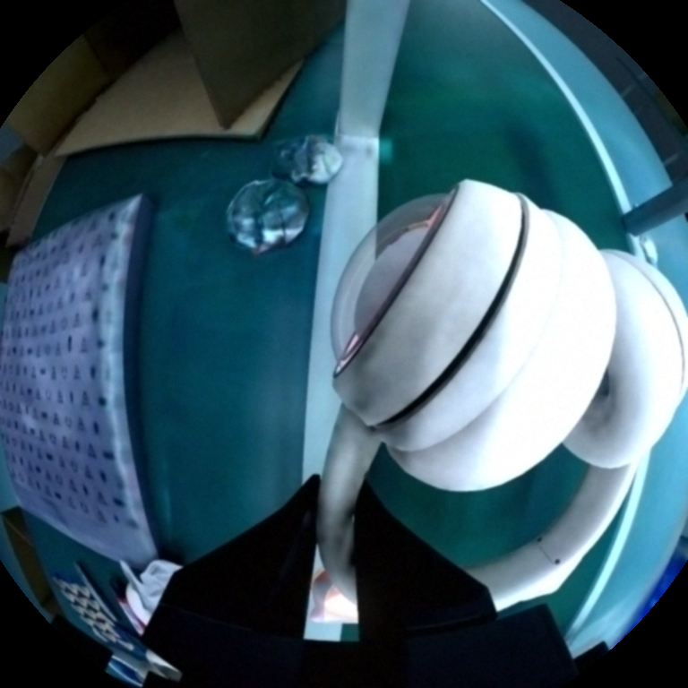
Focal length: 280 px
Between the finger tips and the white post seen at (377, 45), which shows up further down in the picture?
the finger tips
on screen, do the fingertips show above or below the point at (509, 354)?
below
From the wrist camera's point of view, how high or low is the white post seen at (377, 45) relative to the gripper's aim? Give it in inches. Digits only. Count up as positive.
10
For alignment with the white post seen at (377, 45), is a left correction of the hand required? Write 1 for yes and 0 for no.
0
